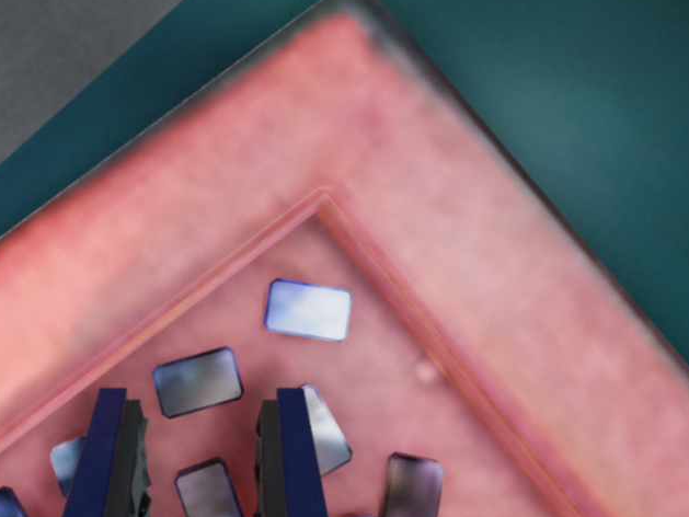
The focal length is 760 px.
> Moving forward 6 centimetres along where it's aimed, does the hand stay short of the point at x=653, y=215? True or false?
false
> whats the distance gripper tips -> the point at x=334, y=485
~2.5 centimetres
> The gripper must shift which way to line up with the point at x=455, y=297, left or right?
right
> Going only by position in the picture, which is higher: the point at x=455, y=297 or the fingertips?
the point at x=455, y=297
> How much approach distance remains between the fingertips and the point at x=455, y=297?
~1.2 centimetres
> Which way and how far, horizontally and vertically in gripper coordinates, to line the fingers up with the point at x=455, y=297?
right 3.7 centimetres, up 2.0 centimetres
